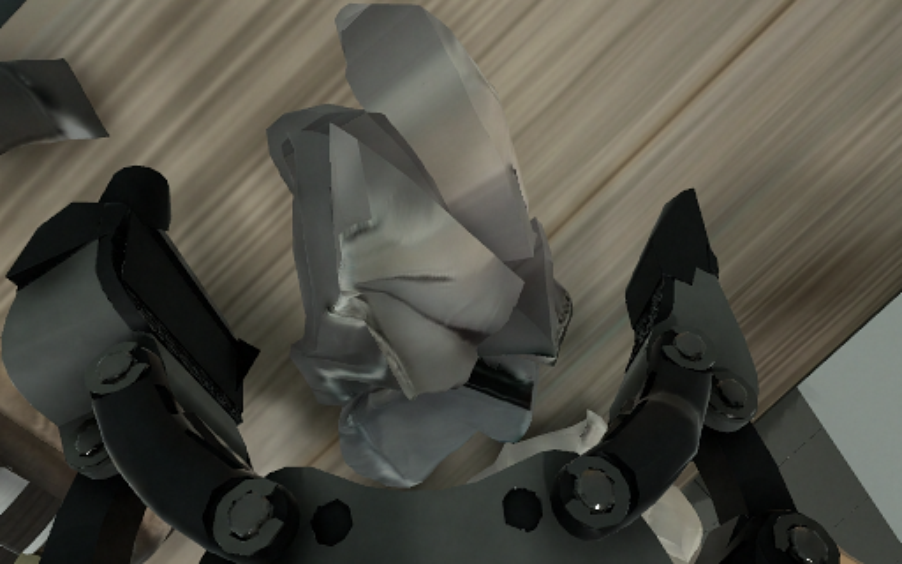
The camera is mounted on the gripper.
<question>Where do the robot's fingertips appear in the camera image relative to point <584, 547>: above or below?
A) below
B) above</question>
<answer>B)</answer>
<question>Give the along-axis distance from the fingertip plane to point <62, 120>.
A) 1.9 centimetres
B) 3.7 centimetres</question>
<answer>A)</answer>
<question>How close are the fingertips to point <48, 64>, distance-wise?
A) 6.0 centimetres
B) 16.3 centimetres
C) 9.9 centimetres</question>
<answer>C)</answer>
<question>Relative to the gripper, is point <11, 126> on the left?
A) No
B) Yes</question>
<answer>B)</answer>
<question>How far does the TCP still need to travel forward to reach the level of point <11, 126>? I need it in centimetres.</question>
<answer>1.5 centimetres</answer>
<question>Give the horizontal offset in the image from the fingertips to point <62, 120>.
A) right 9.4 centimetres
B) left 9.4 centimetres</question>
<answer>B)</answer>
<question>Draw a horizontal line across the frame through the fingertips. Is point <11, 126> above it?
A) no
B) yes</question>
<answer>B)</answer>
